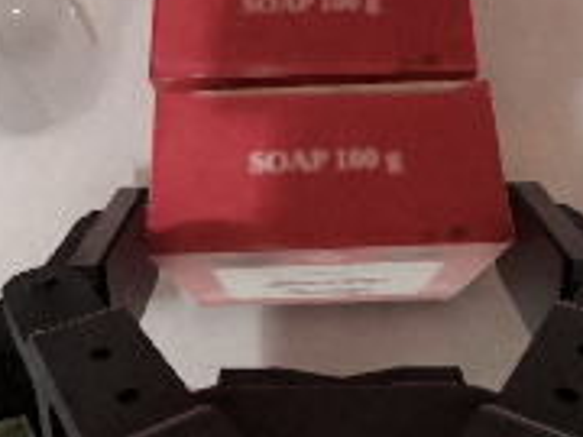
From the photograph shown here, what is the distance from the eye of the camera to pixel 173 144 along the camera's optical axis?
5.58 inches

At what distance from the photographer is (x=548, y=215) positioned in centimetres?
12.9

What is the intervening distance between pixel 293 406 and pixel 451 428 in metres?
0.018

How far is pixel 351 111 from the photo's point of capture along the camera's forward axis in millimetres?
142

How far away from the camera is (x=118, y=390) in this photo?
3.09 inches

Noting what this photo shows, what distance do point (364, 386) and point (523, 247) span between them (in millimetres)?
61

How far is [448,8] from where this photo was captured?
0.486 feet

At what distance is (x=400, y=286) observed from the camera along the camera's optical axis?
17.8 cm

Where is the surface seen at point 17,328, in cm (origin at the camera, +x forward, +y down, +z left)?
(9.8, 1.5, 3.8)

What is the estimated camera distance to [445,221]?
136mm

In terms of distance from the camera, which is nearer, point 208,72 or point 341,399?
point 341,399

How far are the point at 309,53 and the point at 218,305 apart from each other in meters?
0.084

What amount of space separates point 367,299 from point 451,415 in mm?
114

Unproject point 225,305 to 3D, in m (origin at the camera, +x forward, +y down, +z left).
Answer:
(0.200, 0.023, 0.019)

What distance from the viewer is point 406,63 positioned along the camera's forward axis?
14.5 cm
